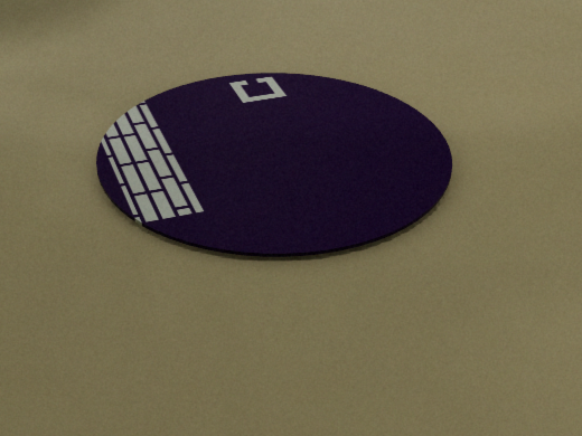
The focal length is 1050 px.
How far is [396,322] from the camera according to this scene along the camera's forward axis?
0.932 ft

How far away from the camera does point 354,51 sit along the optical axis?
42.7 centimetres

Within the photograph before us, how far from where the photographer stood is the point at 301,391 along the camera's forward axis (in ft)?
0.86

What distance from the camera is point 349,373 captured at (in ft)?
0.88

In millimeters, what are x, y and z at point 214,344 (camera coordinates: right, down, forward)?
(-20, 33, 275)

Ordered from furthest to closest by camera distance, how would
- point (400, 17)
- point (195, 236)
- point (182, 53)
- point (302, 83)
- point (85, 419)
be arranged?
point (400, 17)
point (182, 53)
point (302, 83)
point (195, 236)
point (85, 419)

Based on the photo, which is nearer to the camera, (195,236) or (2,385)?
(2,385)

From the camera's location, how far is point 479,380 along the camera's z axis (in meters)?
0.27

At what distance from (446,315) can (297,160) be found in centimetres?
8.8

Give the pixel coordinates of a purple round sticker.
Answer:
[254,145]

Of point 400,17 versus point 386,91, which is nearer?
point 386,91

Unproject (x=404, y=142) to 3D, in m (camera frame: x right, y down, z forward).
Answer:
(0.039, -0.026, 0.361)

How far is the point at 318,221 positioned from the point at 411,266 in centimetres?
3.3

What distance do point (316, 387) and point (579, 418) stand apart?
0.07m

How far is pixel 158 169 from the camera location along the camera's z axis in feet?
1.13

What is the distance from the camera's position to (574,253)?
312 millimetres

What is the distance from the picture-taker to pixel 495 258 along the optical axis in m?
0.31

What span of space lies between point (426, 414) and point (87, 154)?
0.16 metres
